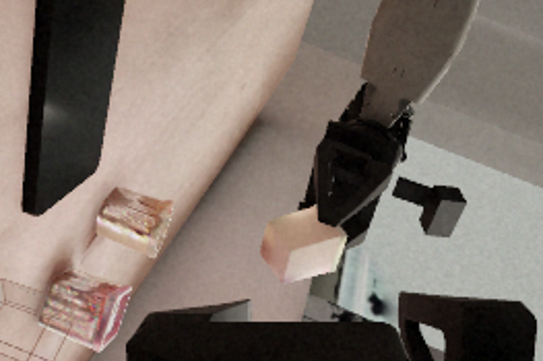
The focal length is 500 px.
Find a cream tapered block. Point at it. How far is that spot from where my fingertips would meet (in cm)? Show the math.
Where the fingertips would meet: at (325, 311), depth ~ 21.2 cm
Cream tapered block: at (306, 240), depth ~ 36.1 cm
Forward = object depth - fingertip depth = 36.1 - 21.2 = 14.9 cm
Right of the fingertips ~ -0.8 cm
Down from the fingertips ~ -1.2 cm
Total distance = sqrt(forward**2 + right**2 + down**2) = sqrt(14.9**2 + (-0.8)**2 + (-1.2)**2) = 15.0 cm
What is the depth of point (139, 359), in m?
0.12
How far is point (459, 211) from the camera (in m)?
0.44
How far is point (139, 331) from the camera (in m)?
0.13
